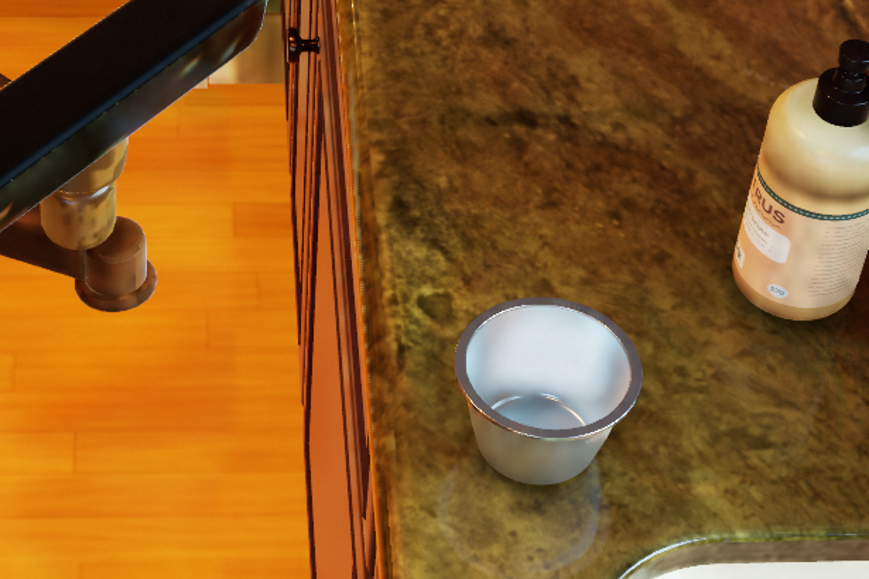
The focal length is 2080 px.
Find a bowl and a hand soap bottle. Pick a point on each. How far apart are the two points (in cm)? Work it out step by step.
Bowl: pixel (589, 380), depth: about 104.3 cm
Hand soap bottle: pixel (784, 209), depth: about 105.1 cm
Offset across the image: about 13.2 cm
Depth offset = 105.1 - 104.3 = 0.8 cm
Straight-line distance = sqrt(offset across the image^2 + depth offset^2) = sqrt(13.2^2 + 0.8^2) = 13.2 cm
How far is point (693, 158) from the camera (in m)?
1.190
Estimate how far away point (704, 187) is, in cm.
117.5
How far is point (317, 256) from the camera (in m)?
1.732
